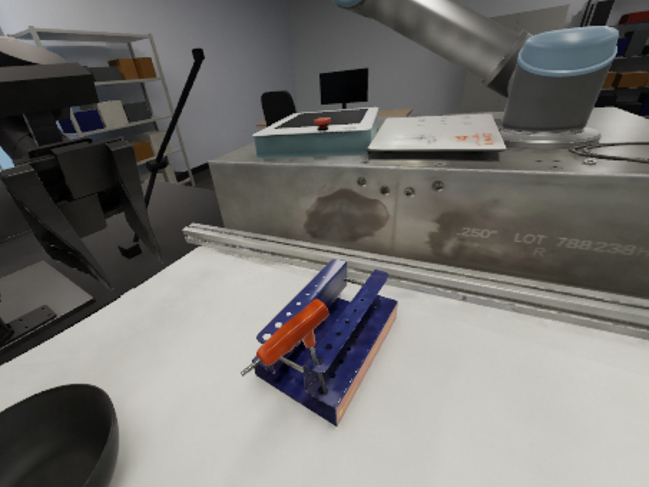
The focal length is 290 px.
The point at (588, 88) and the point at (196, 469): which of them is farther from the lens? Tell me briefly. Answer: The point at (588, 88) is deeper.
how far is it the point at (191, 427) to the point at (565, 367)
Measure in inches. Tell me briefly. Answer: Approximately 17.8 inches.
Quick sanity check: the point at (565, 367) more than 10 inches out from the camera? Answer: Yes.
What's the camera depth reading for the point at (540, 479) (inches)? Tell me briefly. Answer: Estimated at 11.1 inches.
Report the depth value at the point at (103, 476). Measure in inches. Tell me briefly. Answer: That's 8.8 inches.
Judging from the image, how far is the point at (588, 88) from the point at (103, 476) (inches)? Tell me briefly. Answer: approx 29.5 inches
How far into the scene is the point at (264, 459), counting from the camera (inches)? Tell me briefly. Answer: Depth: 11.3 inches.
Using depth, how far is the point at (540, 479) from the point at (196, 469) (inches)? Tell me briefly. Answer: approx 12.8 inches
